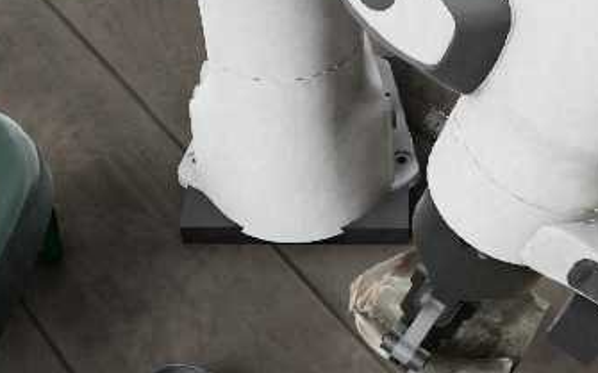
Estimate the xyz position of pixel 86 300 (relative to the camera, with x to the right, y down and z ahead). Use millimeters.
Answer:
(-154, 83, 877)

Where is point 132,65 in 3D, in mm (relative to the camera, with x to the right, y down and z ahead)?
(-147, -108, 1073)

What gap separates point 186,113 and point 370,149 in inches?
8.41

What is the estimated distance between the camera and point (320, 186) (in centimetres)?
86.1

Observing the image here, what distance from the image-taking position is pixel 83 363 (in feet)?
2.743

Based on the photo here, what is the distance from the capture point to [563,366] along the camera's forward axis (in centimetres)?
80.4

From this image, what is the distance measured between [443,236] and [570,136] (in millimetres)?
114

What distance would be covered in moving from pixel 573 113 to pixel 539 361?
0.369 m

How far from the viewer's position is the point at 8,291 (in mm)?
758

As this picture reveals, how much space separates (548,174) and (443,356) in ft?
0.734

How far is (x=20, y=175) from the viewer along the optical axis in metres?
0.804

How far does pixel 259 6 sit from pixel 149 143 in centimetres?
27.2

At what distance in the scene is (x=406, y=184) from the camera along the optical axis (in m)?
0.912

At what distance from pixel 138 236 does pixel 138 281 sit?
0.150 feet

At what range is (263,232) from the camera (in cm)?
88.5

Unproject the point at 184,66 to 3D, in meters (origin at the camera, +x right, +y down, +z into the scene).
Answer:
(-0.101, -0.106, 1.066)

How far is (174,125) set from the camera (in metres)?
1.010

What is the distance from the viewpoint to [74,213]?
94.3 cm
